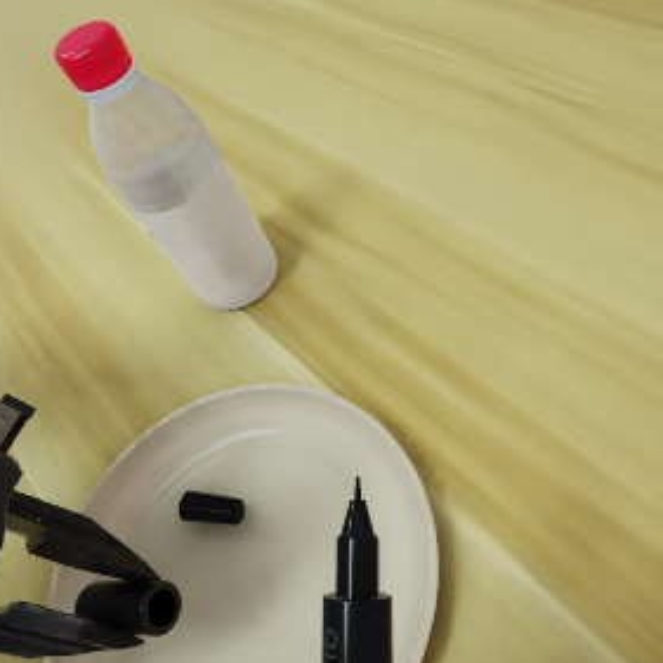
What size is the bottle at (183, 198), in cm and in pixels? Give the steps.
Physical span ≈ 14.5 cm
Edges: (114, 82), (247, 304)
Span in pixels = sqrt((247 - 114)^2 + (304 - 82)^2) = 259 px
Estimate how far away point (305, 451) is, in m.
0.305
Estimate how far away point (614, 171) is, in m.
0.358
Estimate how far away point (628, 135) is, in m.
0.371
